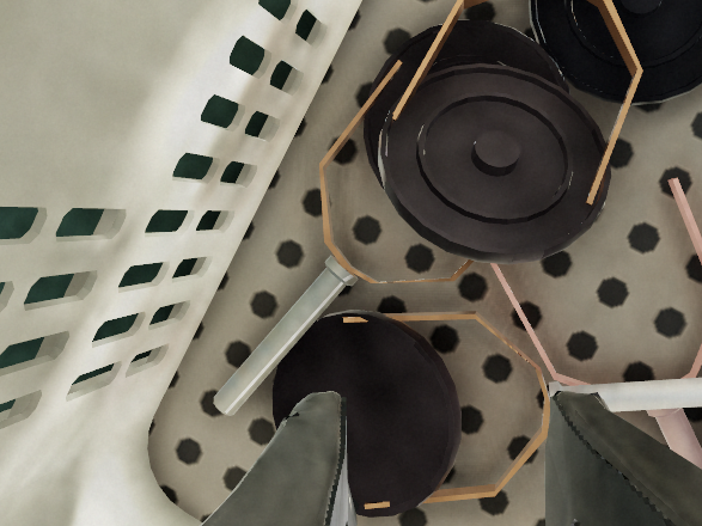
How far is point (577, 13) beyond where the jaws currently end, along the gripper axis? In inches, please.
Roughly 7.8 in ahead of the tips.

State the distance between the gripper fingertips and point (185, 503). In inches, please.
Around 9.2 in to point (185, 503).

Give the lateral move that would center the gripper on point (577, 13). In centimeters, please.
6.1 cm to the right or so.

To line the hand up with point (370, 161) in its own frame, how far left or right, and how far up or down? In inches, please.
You'd move 0.1 in to the left and 1.6 in down.

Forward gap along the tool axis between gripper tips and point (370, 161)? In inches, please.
About 7.4 in along the axis.

